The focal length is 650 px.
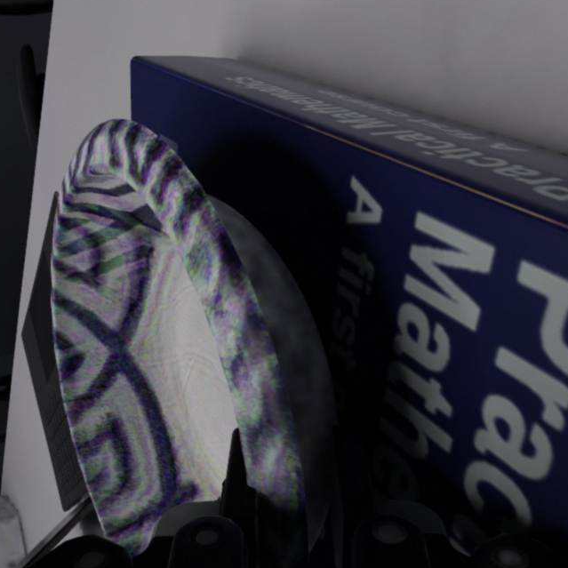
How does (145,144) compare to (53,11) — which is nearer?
(145,144)

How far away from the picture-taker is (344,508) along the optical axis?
0.386ft

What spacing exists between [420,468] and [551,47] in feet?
0.324

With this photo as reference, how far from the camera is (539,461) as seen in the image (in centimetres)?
11.1

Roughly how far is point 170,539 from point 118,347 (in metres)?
0.129

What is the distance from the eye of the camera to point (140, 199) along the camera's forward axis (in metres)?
0.195

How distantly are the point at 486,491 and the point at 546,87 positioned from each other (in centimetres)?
9.2

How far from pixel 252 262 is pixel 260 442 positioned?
0.142 ft

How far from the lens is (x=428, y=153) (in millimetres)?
135

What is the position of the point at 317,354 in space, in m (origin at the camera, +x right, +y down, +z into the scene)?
(0.008, 0.016, 0.148)

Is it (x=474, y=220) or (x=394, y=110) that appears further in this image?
(x=394, y=110)

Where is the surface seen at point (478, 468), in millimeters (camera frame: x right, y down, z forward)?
(37, 35, 124)

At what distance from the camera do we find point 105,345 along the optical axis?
23.4cm

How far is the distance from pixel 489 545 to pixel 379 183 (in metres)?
0.072

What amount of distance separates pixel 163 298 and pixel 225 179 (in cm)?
5.6

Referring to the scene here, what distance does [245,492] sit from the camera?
0.405ft

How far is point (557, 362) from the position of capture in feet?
0.344

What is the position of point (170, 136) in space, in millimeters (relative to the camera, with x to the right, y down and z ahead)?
(-40, -51, 227)

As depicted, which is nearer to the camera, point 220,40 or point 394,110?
point 394,110

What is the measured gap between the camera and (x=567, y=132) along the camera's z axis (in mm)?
147

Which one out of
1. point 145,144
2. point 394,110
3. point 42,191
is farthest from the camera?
point 42,191

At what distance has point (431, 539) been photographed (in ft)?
0.374

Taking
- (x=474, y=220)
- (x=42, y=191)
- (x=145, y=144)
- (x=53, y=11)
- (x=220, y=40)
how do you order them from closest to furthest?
(x=474, y=220) → (x=145, y=144) → (x=220, y=40) → (x=53, y=11) → (x=42, y=191)
